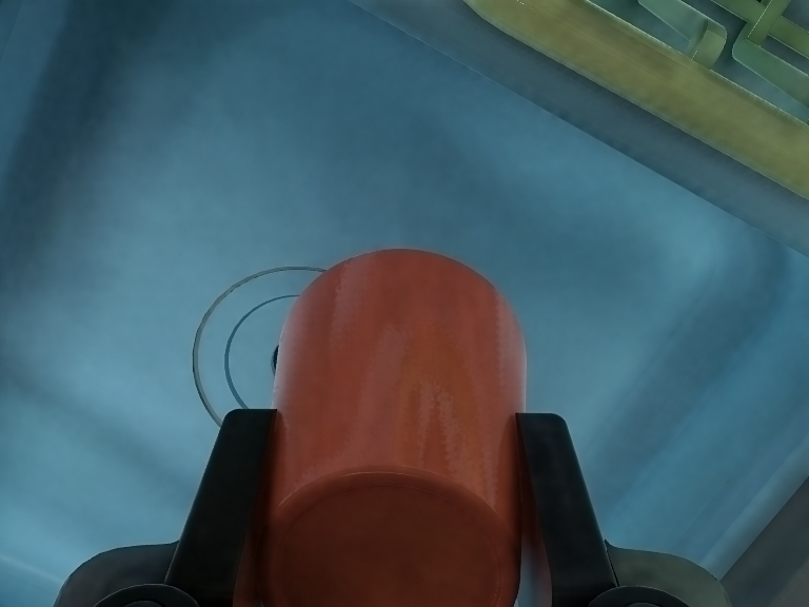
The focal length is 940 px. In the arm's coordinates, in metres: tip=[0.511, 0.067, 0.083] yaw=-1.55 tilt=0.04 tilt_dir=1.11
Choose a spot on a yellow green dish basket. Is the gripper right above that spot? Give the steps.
Yellow green dish basket: pixel (616, 67)
Spot straight below the gripper: (413, 224)
Error right in the image: about 0.034 m
Error up in the image: about 0.048 m
Image right, in the arm's axes = (cos(yaw), sin(yaw)) = (cos(-1.55), sin(-1.55)) = (0.021, -1.000)
Image up, in the arm's axes = (-sin(yaw), cos(yaw)) = (1.000, 0.021)
Move = error right * image right + error up * image up = 0.034 * (0.021, -1.000) + 0.048 * (1.000, 0.021) = (0.049, -0.033) m
Goal = tip + move = (0.511, 0.067) + (0.049, -0.033) = (0.560, 0.034) m
Length of the move = sqrt(0.049^2 + (-0.033)^2) = 0.059 m
Lined up (within 0.02 m)? 0.059 >= 0.02, so no
